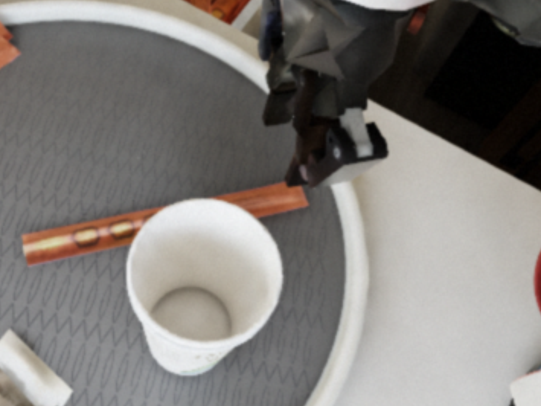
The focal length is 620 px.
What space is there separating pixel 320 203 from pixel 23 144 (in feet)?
0.807

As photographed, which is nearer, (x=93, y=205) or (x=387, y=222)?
(x=93, y=205)

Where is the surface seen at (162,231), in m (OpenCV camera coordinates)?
(-0.064, 0.017, 0.363)

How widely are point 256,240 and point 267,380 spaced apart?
0.129 meters

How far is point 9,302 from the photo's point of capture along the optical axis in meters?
0.428

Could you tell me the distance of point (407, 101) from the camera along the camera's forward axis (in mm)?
1769

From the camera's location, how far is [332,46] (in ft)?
0.976

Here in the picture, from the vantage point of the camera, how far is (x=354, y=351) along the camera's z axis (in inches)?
17.76

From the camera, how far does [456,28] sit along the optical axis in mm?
1546

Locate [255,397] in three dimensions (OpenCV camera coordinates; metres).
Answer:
(-0.011, 0.138, 0.433)

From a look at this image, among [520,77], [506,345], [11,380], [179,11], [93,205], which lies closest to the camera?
[11,380]

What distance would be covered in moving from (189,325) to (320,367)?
103mm

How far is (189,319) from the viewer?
432 millimetres

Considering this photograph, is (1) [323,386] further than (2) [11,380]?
Yes

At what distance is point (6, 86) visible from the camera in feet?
1.673

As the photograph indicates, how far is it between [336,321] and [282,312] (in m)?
0.042

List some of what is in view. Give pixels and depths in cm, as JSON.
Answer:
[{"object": "reddish-brown packet", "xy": [55, 244], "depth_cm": 44.9}, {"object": "paper cup", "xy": [215, 278], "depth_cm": 42.8}]

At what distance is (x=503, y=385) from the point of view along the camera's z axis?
500 mm
